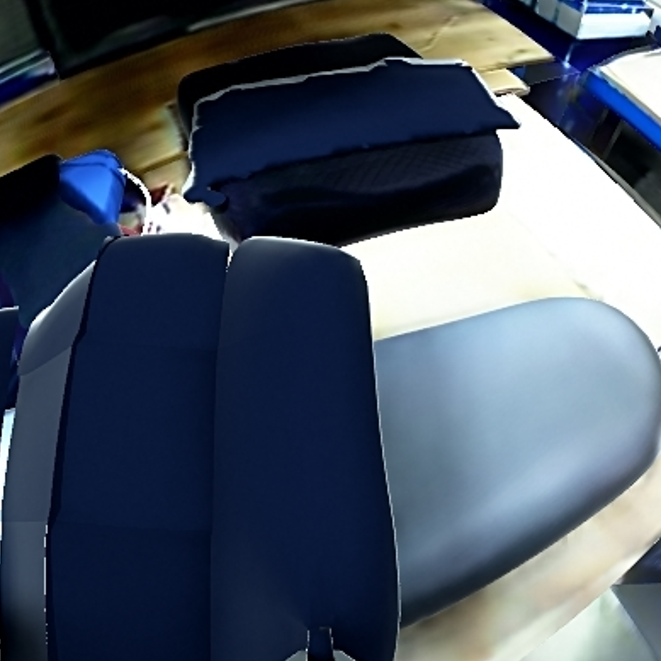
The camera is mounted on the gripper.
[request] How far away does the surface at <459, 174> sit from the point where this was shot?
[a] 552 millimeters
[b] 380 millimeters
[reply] a
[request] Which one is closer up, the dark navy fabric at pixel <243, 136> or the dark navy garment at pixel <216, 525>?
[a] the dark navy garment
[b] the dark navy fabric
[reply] a
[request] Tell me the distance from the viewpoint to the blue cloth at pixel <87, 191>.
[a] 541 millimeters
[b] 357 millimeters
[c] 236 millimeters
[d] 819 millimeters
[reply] a
